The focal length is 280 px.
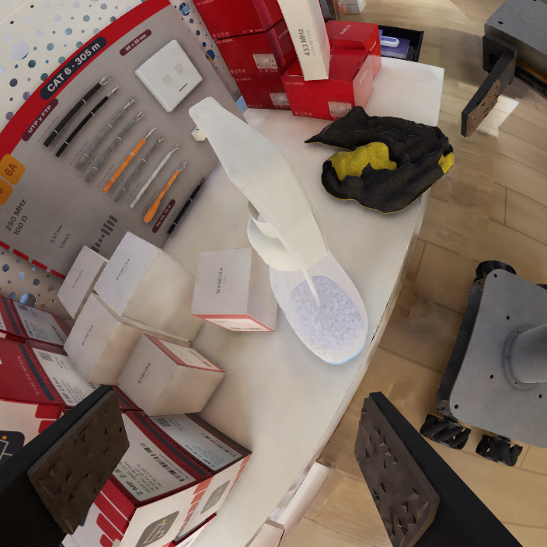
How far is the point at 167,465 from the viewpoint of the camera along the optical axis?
0.17 metres

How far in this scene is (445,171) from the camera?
32.0 cm

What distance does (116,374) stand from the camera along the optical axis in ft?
0.80

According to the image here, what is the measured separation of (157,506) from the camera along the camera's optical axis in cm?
12.0

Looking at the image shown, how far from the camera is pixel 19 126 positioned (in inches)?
6.90

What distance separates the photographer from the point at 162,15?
24.4 centimetres

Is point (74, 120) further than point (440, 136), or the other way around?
point (440, 136)

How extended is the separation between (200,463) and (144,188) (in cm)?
34.9

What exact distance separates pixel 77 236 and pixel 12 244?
0.09 meters

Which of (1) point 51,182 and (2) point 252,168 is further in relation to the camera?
(1) point 51,182

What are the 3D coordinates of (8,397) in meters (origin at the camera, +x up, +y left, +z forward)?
(-0.085, 0.175, 0.109)

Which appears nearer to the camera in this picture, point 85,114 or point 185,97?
point 85,114

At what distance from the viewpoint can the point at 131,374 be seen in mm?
236

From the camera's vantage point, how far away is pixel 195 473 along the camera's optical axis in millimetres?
174

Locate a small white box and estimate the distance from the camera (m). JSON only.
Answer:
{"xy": [226, 297], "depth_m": 0.242}

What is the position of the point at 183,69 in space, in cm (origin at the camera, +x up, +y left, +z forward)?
(30.0, 13.0, 31.1)

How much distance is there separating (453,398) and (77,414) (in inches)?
33.24

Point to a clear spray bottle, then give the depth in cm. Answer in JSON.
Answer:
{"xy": [307, 297], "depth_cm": 13.8}

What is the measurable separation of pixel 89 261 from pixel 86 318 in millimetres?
71
